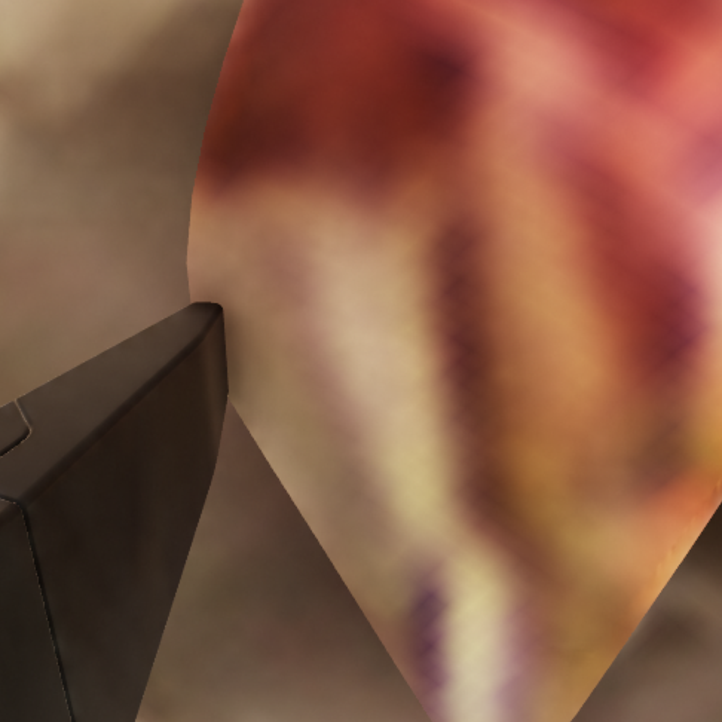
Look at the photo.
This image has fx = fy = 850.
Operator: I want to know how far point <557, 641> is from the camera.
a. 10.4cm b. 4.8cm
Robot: a.
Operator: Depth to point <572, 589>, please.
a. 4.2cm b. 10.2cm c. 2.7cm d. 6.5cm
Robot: b.
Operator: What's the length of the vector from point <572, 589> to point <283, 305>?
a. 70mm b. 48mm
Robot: b.
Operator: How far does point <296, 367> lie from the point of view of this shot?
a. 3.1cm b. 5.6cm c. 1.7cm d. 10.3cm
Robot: d.
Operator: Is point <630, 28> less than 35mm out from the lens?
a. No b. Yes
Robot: a.
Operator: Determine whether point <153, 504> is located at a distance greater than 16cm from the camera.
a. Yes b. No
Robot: b.
